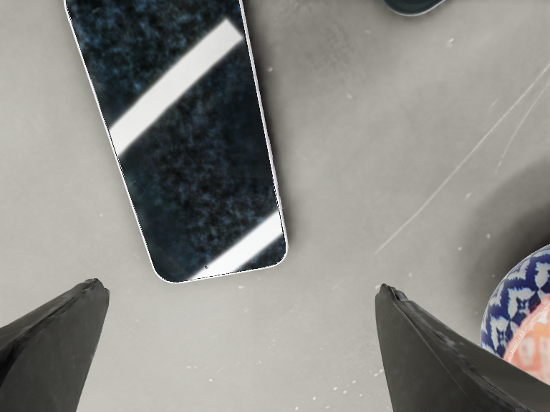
Weighing pixel (443, 405) against pixel (312, 158) for camera distance, the nearer is pixel (443, 405).
Weighing the black phone at (185, 158) against pixel (165, 360) for camera distance, the nearer is the black phone at (185, 158).
Weighing pixel (168, 298) against pixel (213, 209) for camera distance, the nearer is pixel (213, 209).
Weighing pixel (313, 272) against pixel (92, 126) for camera distance, the nearer is pixel (92, 126).
From pixel (443, 405) to pixel (92, 126) it is 7.2 inches.
A string stretched from pixel (168, 298) to the black phone at (185, 158) would measure 3.5 inches.
